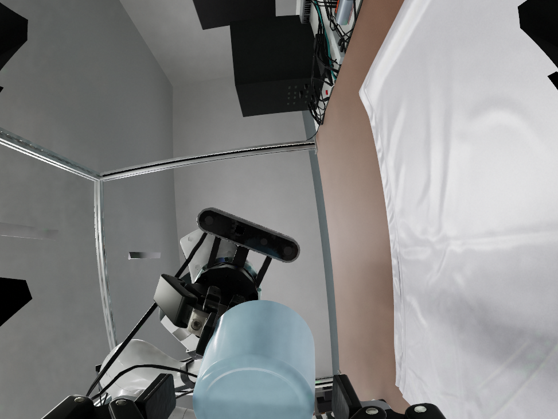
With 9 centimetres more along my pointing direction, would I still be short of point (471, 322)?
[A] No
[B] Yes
B
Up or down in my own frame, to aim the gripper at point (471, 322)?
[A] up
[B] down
B
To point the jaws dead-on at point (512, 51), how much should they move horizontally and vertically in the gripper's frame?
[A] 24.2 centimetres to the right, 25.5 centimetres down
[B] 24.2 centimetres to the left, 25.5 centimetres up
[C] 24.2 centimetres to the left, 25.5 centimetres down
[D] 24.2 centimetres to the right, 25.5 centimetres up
D
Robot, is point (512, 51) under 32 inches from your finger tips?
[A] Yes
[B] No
A
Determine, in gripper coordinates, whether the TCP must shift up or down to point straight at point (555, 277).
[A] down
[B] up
B
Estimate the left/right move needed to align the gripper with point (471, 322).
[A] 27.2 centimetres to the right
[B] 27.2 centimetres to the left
A
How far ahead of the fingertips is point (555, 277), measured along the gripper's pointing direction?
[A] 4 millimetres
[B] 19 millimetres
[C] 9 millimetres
B
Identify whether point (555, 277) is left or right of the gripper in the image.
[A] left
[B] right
B
